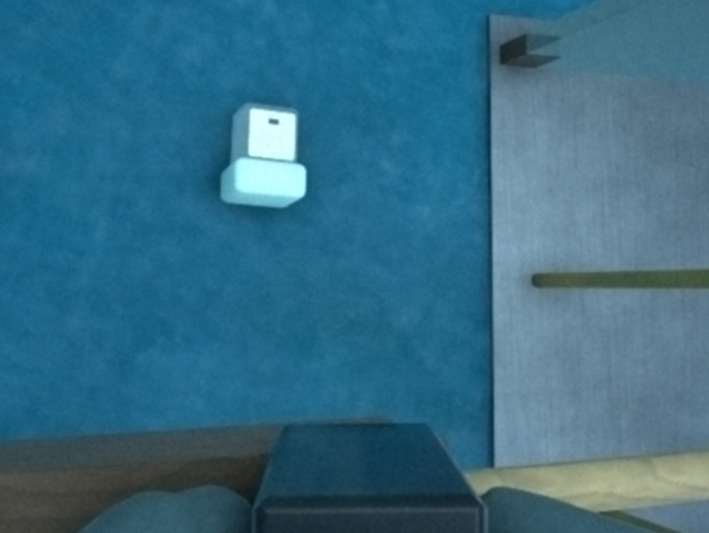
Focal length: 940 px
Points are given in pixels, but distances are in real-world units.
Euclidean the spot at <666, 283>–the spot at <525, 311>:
8 centimeters
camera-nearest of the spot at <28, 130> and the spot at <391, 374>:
The spot at <28, 130>
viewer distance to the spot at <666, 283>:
30 centimeters
